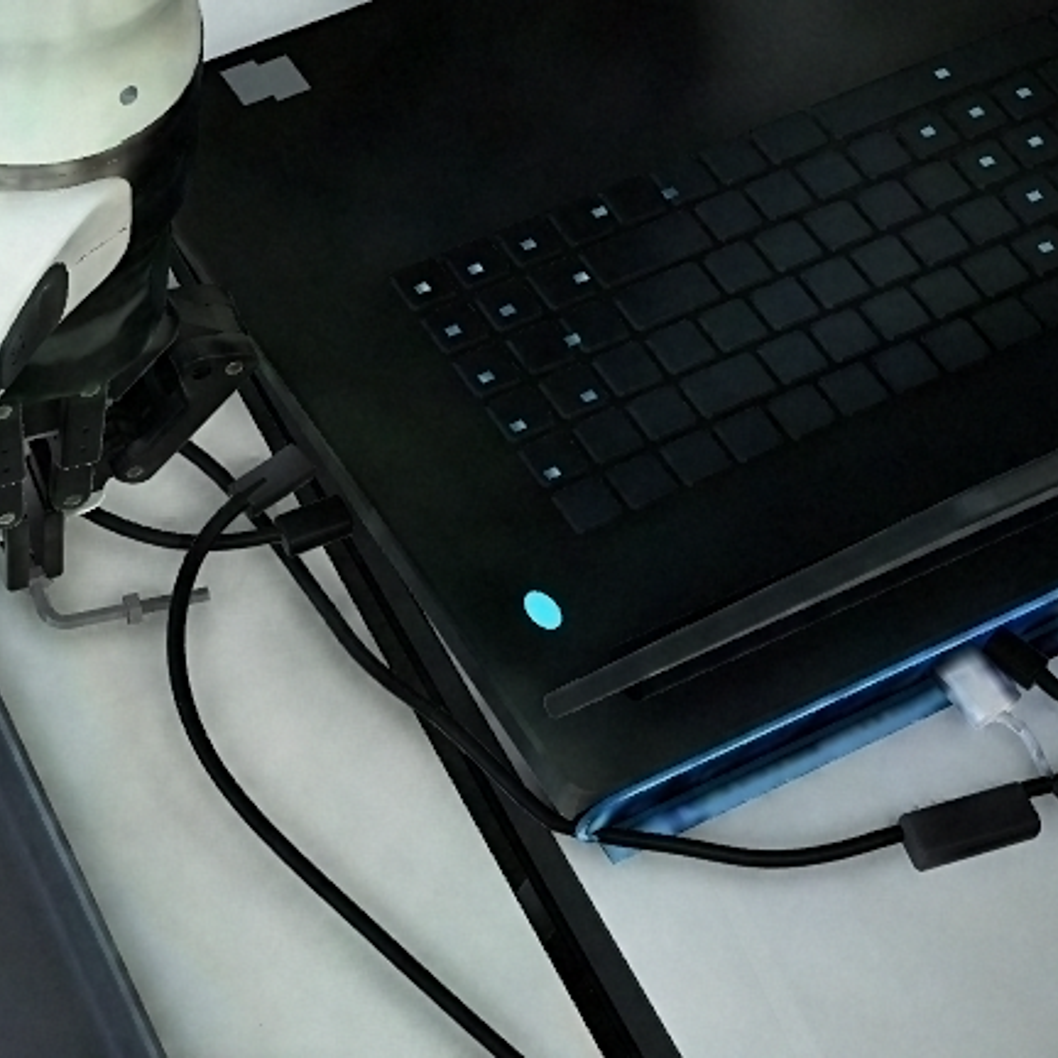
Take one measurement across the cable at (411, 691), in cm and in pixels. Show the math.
Physical size ~ 11.5 cm
Edge pixels: (286, 569), (556, 832)
Size in the image = sqrt((556 - 286)**2 + (832 - 569)**2) = 377 px
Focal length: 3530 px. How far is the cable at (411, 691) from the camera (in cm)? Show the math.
Distance = focal length * physical size / size in the image = 3530 * 11.5 / 377 = 107.7 cm
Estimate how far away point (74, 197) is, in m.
0.844
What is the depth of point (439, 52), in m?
1.130
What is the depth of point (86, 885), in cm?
96.4
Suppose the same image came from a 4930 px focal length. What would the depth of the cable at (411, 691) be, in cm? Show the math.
Distance = focal length * physical size / size in the image = 4930 * 11.5 / 377 = 150.4 cm
